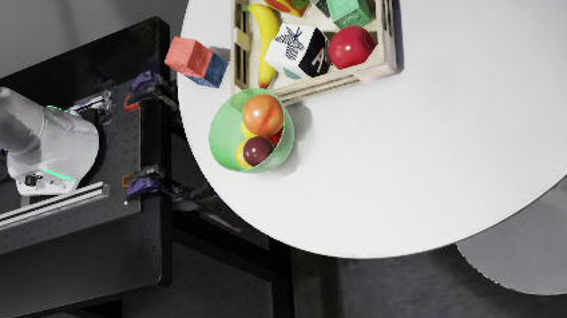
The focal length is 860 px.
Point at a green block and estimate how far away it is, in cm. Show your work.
Position in the image: (338, 3)
Endpoints: (330, 13), (366, 2)
Size in pixels = √((366 - 330)² + (13 - 2)²) = 38 px
Actual size ≈ 6.6 cm
Distance from the camera = focal length · actual size / size in pixels = 860 · 6.6 / 38 = 149.4 cm
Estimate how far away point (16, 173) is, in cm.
177.4
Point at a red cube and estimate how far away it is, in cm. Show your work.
Position in the image: (179, 55)
Endpoints: (168, 49), (208, 64)
Size in pixels = √((208 - 168)² + (64 - 49)²) = 43 px
Actual size ≈ 7.6 cm
Distance from the camera = focal length · actual size / size in pixels = 860 · 7.6 / 43 = 152.0 cm
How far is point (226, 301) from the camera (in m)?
2.771
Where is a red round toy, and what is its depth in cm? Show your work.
Position in the image: (352, 48)
Endpoints: (329, 53), (373, 38)
Size in pixels = √((373 - 329)² + (53 - 38)²) = 46 px
Actual size ≈ 7.9 cm
Distance from the camera = focal length · actual size / size in pixels = 860 · 7.9 / 46 = 147.7 cm
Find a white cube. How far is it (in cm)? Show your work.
Position in the image: (308, 42)
Endpoints: (275, 36), (328, 68)
Size in pixels = √((328 - 275)² + (68 - 36)²) = 62 px
Actual size ≈ 10.7 cm
Distance from the camera = focal length · actual size / size in pixels = 860 · 10.7 / 62 = 148.4 cm
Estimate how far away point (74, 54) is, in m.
1.980
